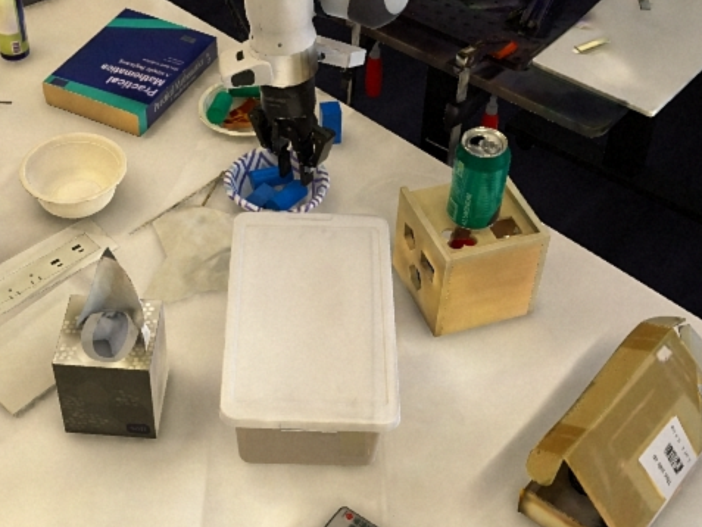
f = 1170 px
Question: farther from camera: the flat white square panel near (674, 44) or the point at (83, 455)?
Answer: the flat white square panel near (674, 44)

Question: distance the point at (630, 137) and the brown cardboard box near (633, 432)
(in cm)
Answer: About 150 cm.

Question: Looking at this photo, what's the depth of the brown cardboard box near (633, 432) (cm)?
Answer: 132 cm from the camera.

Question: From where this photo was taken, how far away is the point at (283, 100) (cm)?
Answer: Close to 153 cm.

